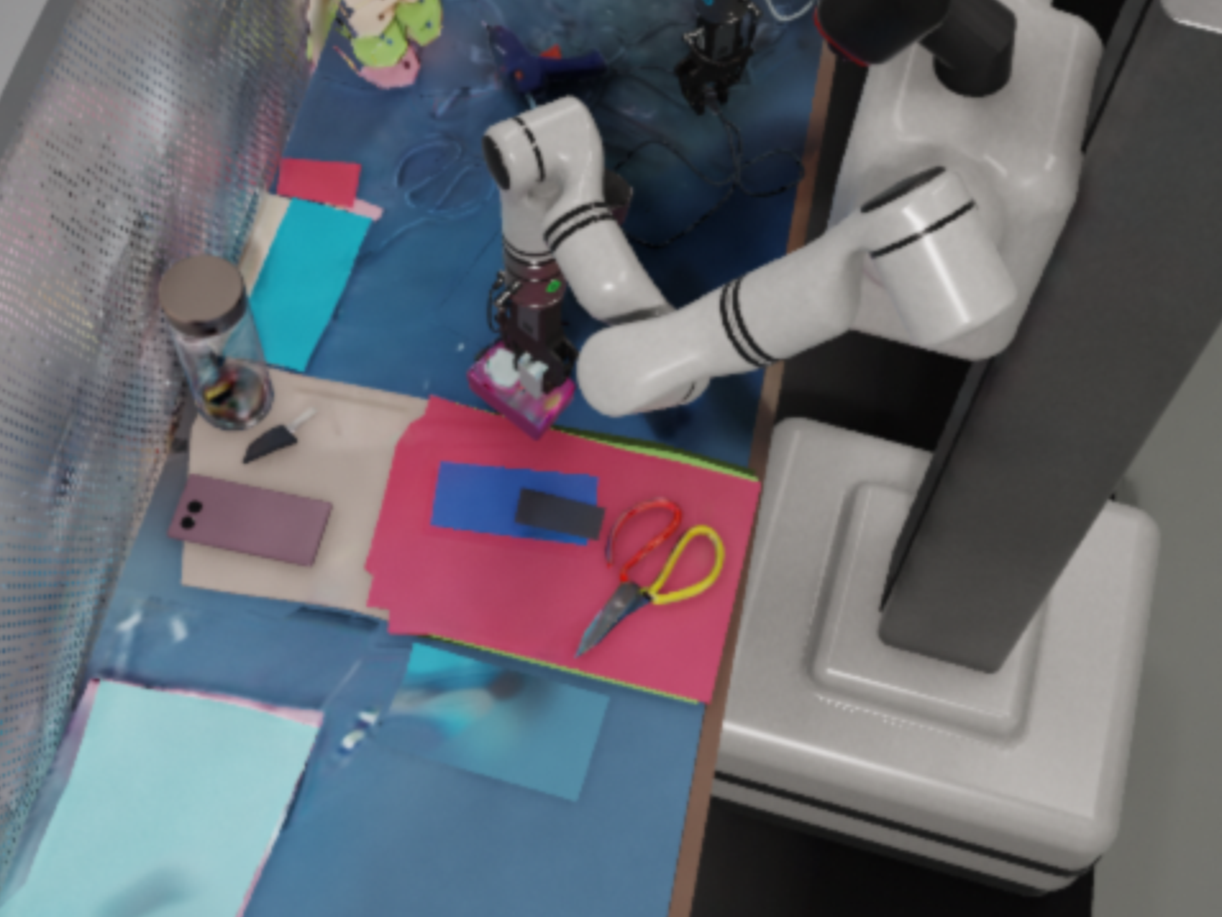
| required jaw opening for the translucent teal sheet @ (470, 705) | 0.3 ft |
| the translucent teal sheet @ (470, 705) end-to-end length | 0.6 ft |
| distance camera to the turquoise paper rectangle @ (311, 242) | 5.9 ft |
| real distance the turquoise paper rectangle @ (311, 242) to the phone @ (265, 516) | 1.1 ft |
